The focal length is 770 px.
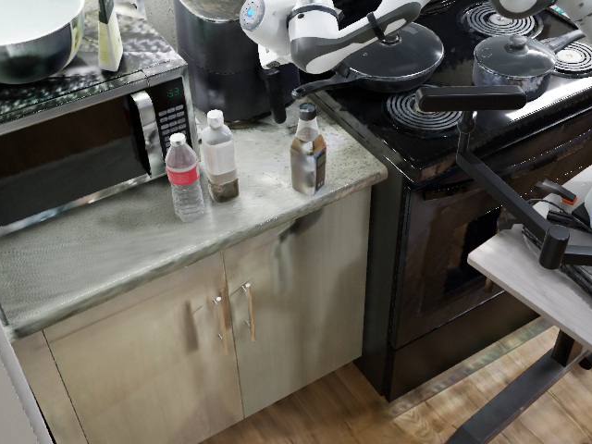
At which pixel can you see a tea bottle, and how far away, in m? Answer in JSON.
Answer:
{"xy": [307, 162], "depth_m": 1.619}

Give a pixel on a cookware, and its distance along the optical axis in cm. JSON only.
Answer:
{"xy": [524, 56], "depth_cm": 180.0}

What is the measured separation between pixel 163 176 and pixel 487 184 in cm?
80.3

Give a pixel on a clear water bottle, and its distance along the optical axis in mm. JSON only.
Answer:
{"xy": [185, 175], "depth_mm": 1547}

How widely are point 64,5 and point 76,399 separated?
0.854 m

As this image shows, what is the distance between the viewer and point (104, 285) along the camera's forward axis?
59.88 inches

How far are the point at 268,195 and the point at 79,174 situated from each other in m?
0.402

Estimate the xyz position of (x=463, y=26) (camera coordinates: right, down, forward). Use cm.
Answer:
(45.7, -53.3, 209.5)

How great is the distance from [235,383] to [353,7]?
41.03 inches

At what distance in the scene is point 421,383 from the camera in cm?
232.7

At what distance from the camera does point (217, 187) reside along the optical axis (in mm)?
1648

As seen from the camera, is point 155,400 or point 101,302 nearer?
point 101,302

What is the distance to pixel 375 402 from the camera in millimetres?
2315

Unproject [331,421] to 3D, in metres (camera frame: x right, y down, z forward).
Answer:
(0.105, 0.588, 2.273)

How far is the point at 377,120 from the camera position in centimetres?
180.3

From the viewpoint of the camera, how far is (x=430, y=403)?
2307mm

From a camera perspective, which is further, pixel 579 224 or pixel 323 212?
pixel 323 212

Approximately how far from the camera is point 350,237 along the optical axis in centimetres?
191.1

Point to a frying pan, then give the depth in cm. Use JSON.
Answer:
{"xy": [304, 92], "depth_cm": 171.9}

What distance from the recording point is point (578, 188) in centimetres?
174.5
